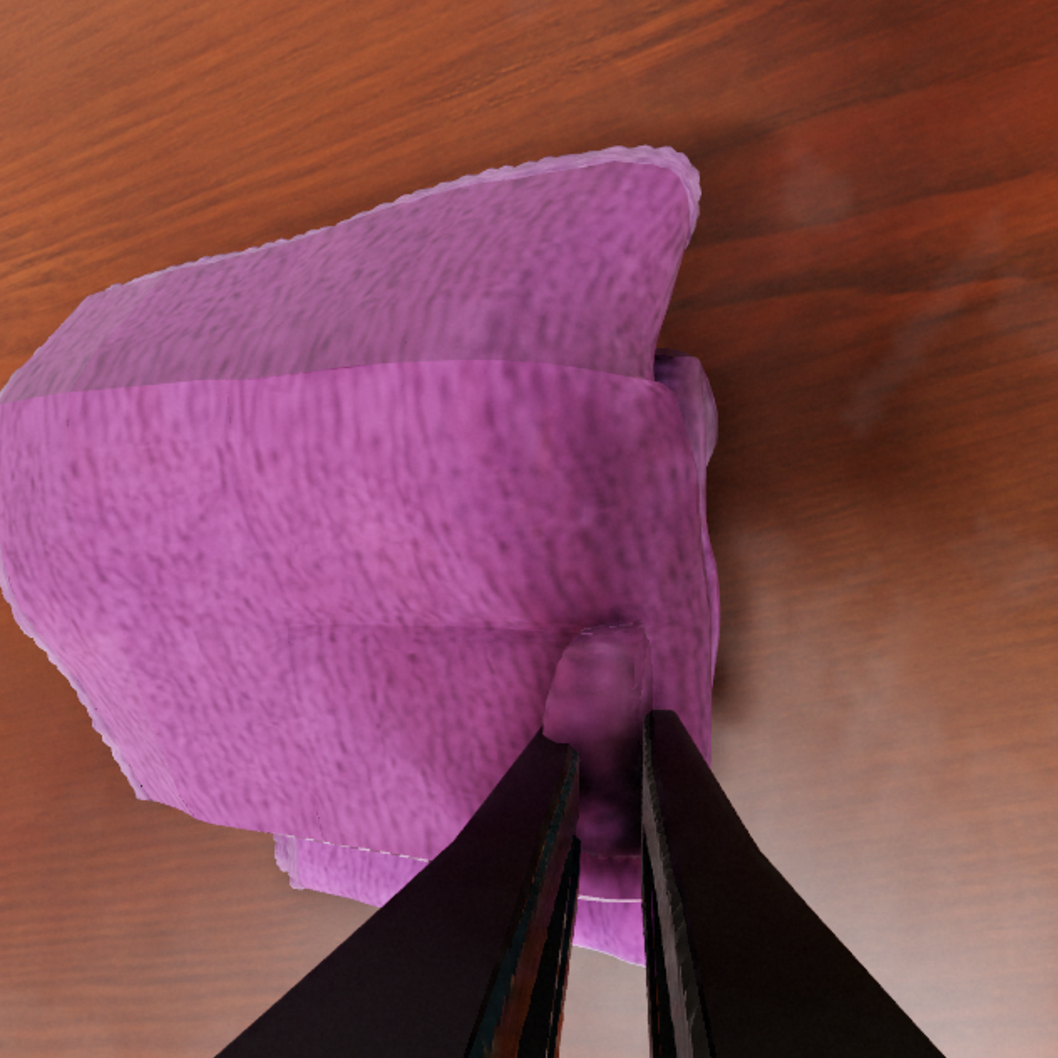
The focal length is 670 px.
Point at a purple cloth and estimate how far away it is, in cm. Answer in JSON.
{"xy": [444, 571], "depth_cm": 10.0}
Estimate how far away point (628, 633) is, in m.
0.091
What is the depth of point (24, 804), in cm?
20.8
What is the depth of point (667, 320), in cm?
16.3
